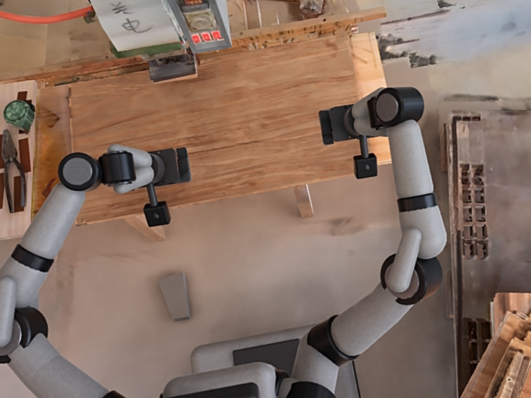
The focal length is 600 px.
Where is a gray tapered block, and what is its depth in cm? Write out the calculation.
Position in the image: (179, 308)
Opposite edges: (170, 275), (184, 319)
Apparent size = sqrt((184 - 170)^2 + (319 - 275)^2) = 46 px
Actual size ≈ 15.3 cm
Distance from the camera = focal length * actual size / apparent size = 600 * 15.3 / 46 = 199.6 cm
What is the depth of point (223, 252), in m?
2.059
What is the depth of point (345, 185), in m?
2.099
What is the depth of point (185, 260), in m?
2.060
